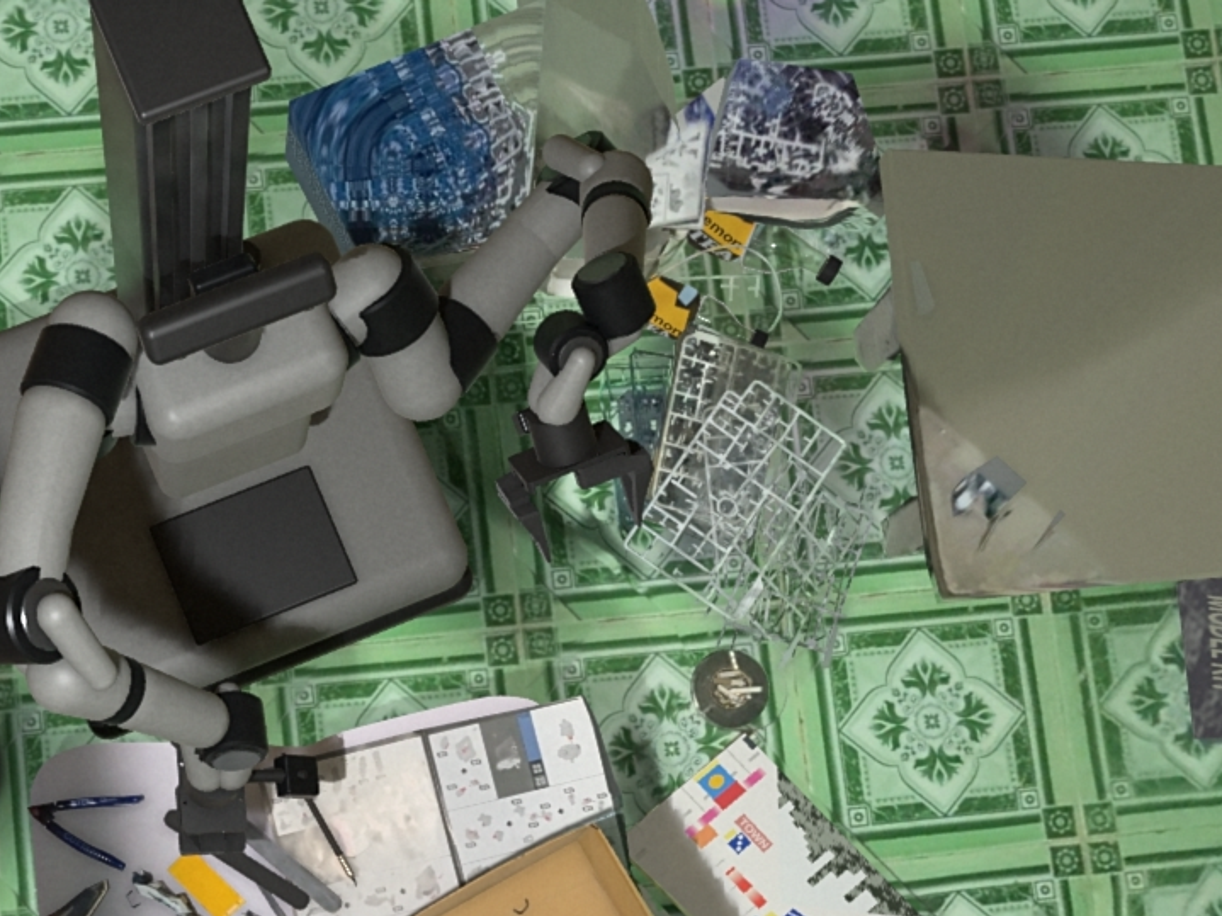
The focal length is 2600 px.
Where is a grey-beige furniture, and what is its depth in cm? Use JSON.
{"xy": [1091, 286], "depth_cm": 296.7}
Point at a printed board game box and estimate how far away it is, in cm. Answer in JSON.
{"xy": [774, 884], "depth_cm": 307.6}
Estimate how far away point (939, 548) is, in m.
2.909
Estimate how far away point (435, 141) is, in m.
3.086
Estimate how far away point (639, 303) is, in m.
2.330
